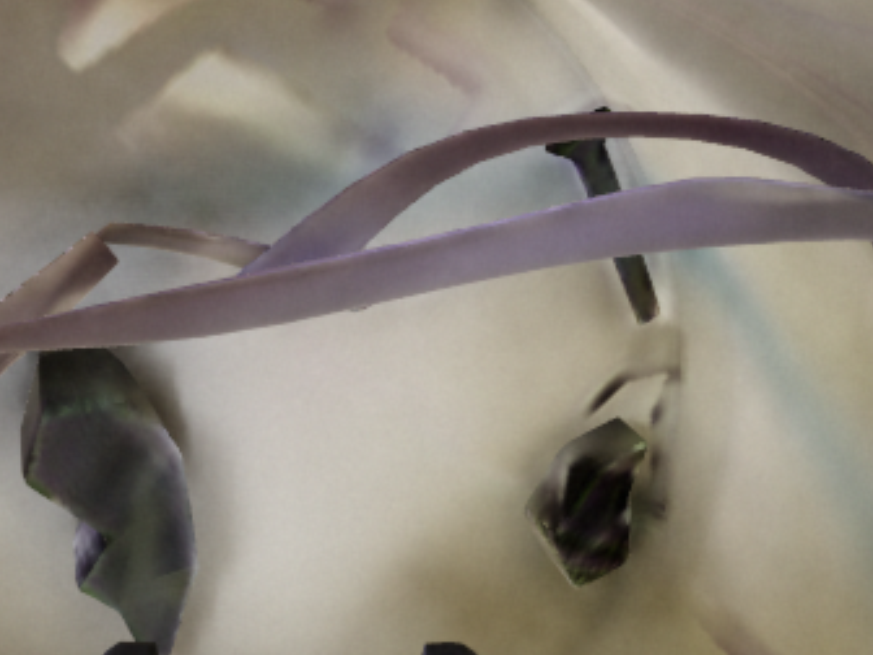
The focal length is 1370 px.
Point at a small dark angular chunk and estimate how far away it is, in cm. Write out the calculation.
Location: (598, 536)
Edges: (545, 553), (646, 452)
Apparent size = sqrt((646 - 545)**2 + (553 - 452)**2) = 143 px
Actual size ~ 1.6 cm
Distance = focal length * actual size / apparent size = 1370 * 1.6 / 143 = 15.3 cm
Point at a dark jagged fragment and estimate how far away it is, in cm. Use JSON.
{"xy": [76, 427], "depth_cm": 12.3}
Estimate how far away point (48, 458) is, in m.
0.12
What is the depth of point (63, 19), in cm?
11.5
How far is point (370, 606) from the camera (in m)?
0.15
